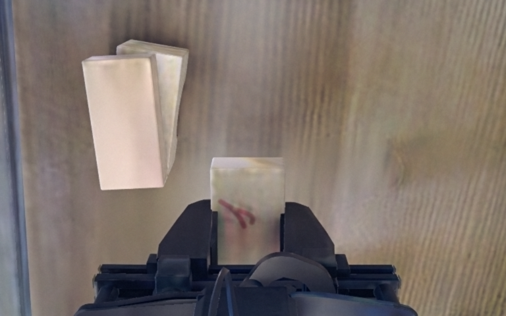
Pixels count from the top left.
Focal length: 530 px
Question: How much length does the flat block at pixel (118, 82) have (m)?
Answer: 0.060

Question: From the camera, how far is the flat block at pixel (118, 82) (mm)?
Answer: 225

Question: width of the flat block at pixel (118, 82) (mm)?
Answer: 31

